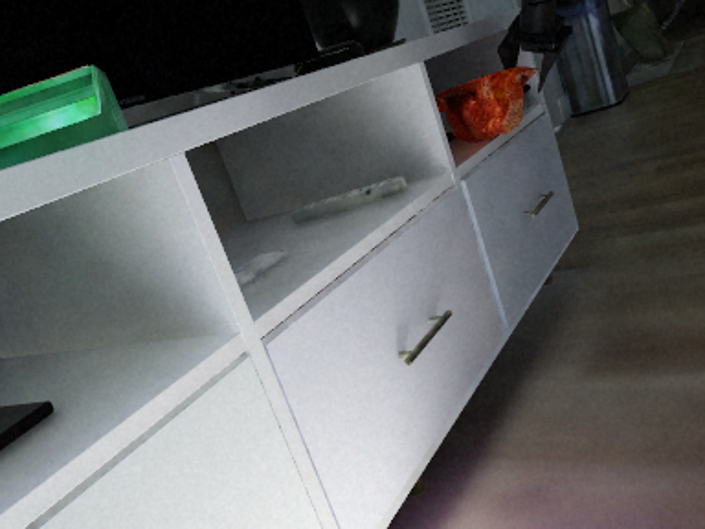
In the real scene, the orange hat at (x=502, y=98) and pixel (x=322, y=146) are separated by 0.3 m, point to point.
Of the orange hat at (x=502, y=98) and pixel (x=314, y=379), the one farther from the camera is the orange hat at (x=502, y=98).
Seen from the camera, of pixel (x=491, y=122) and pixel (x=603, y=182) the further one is pixel (x=603, y=182).
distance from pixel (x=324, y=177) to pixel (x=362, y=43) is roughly 0.4 m
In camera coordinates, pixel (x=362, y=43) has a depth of 1.4 m.
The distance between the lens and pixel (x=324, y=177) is 1.2 m.
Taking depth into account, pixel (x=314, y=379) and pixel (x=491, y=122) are 0.7 m apart.
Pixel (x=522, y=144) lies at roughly 1.3 m from the camera.
